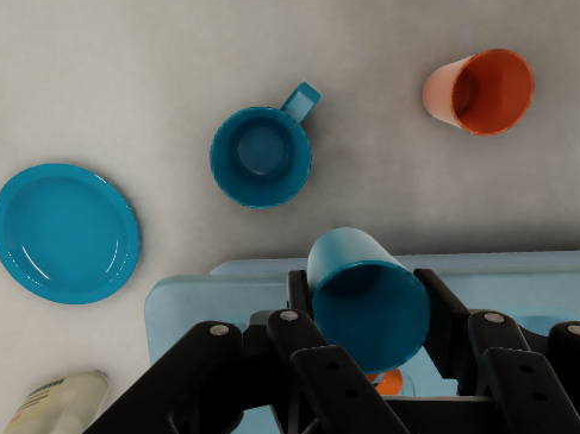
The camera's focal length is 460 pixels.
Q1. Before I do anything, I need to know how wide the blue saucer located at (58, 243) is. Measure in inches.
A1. Around 3.8 in.

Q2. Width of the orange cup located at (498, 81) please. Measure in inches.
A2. Around 2.2 in.

